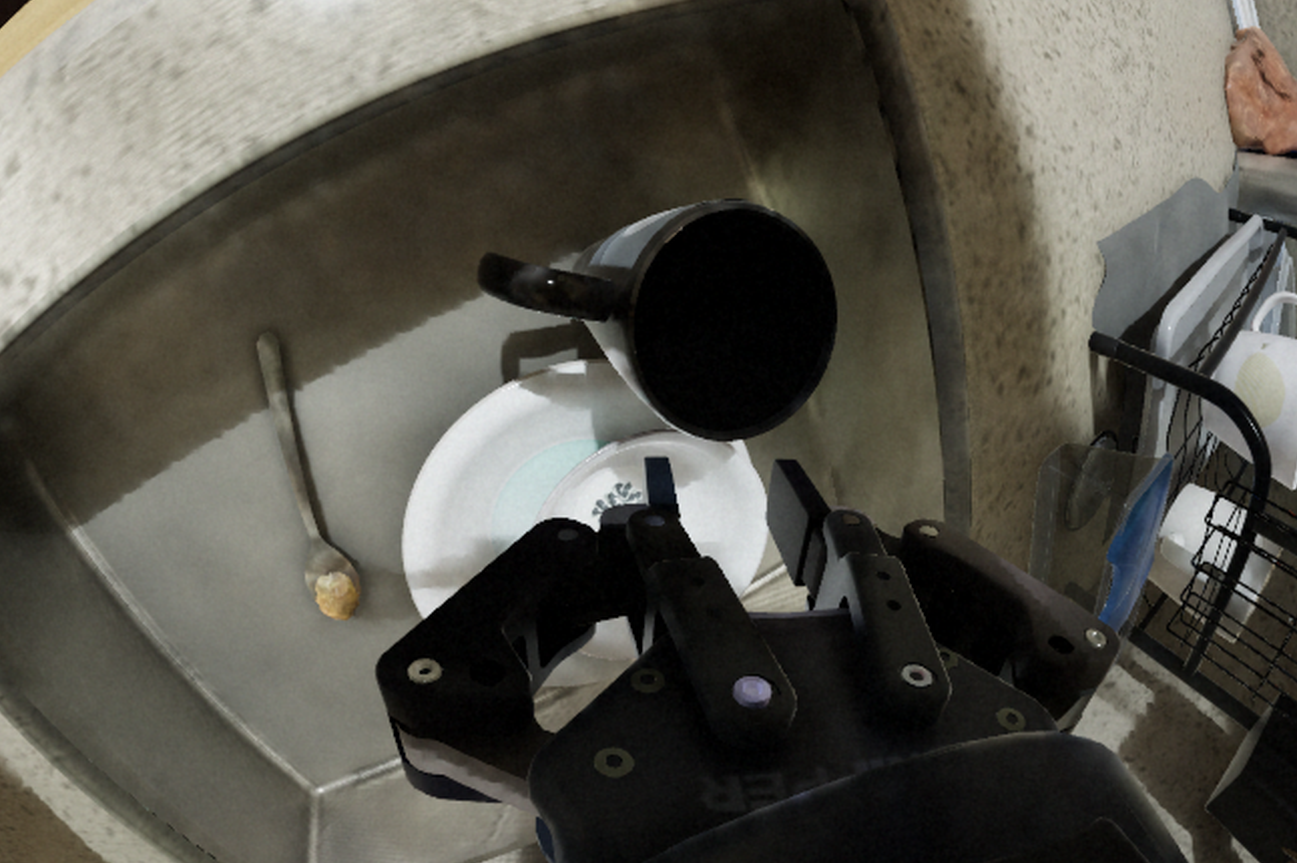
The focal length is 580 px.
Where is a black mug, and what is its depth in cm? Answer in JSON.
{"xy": [675, 328], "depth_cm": 31.3}
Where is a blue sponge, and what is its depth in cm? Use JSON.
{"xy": [1135, 550], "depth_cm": 22.7}
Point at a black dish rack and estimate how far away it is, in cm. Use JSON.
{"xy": [1221, 396], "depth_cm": 19.1}
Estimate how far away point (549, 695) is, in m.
0.44
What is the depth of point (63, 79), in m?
0.10
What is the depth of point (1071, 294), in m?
0.26
